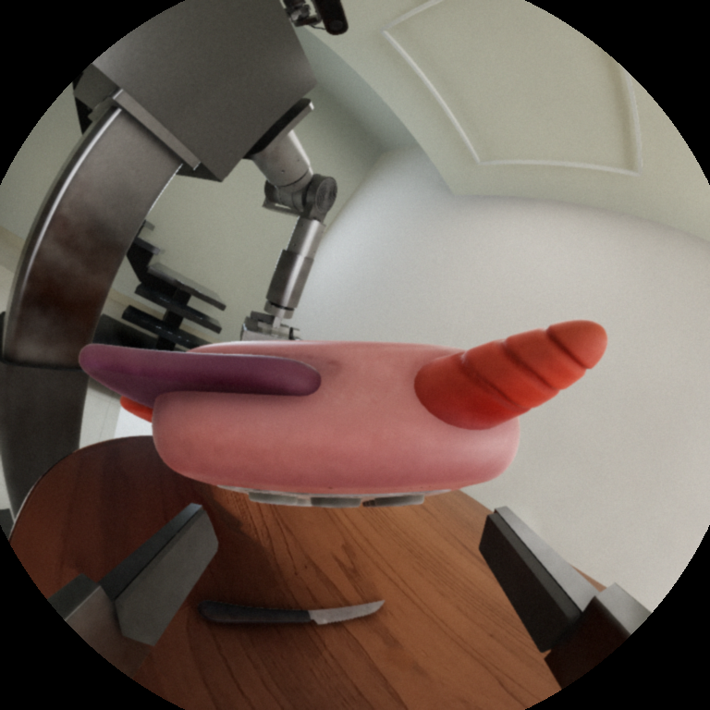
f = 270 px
<question>Depth of the black handled knife located at (214, 607) from the viewer, in cm? Return JSON.</question>
<answer>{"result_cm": 11.7}</answer>
<question>Depth of the pink toy phone located at (201, 404) from the viewer, in cm? Return JSON.</question>
<answer>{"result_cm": 2.9}</answer>
<question>Depth of the surface at (64, 358) from the viewer, in cm? Return JSON.</question>
<answer>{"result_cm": 21.0}</answer>
<question>Depth of the surface at (86, 451) from the viewer, in cm? Return JSON.</question>
<answer>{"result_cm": 16.3}</answer>
<question>Depth of the surface at (418, 630) from the viewer, in cm? Return JSON.</question>
<answer>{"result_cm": 17.6}</answer>
<question>Depth of the surface at (345, 581) from the viewer, in cm? Return JSON.</question>
<answer>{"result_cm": 22.3}</answer>
<question>How far does the black handled knife located at (214, 607) sit from the pink toy phone located at (201, 404), in cm? Return JSON.</question>
<answer>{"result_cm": 21.6}</answer>
<question>Work out how far the surface at (336, 483) is from the camera's viewpoint. I need it in cm. Return JSON.</question>
<answer>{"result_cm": 3.0}</answer>
